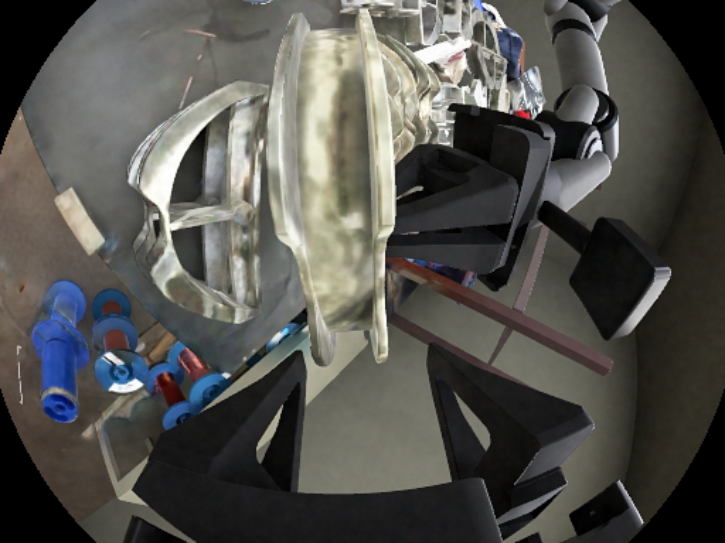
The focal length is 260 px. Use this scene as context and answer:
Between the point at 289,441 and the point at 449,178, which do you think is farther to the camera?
the point at 449,178

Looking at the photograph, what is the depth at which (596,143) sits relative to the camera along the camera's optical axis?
120 mm

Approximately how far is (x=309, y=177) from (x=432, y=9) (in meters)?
0.428

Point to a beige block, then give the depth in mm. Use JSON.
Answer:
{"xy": [84, 232], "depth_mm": 110}

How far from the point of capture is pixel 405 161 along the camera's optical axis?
0.416ft

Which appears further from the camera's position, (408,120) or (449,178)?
(408,120)

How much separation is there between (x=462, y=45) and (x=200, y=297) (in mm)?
522

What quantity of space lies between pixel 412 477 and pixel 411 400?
0.537 meters

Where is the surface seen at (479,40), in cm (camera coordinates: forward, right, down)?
(39.8, 27.2, -53.9)

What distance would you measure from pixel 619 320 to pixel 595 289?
0.066 ft

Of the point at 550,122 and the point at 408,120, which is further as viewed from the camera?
the point at 408,120

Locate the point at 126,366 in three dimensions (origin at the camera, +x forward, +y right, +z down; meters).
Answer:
(0.554, -0.749, 0.304)

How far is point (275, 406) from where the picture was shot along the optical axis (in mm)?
71

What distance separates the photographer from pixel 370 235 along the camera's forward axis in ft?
0.269

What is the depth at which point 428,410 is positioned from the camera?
1.547m

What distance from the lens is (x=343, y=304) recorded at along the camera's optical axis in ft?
0.332

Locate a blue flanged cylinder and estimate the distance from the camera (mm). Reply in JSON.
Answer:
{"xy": [77, 349], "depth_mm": 428}

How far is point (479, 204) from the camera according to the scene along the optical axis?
0.096 meters

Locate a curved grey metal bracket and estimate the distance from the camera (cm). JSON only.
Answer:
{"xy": [323, 106], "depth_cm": 6.8}

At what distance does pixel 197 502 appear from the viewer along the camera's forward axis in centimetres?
2.8

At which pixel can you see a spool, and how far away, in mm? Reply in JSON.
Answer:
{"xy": [68, 296], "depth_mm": 536}
